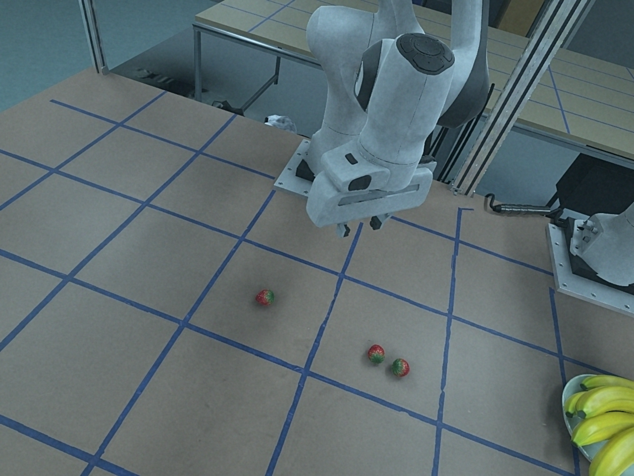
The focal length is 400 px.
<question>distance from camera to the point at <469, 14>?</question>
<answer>535 mm</answer>
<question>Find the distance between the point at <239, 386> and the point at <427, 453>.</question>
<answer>328 mm</answer>
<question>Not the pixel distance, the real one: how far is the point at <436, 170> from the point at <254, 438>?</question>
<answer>1518 mm</answer>
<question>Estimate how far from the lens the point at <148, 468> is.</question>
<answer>571 mm</answer>
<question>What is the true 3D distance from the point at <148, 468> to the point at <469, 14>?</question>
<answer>769 mm</answer>
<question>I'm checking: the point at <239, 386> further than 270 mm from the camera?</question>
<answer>Yes</answer>
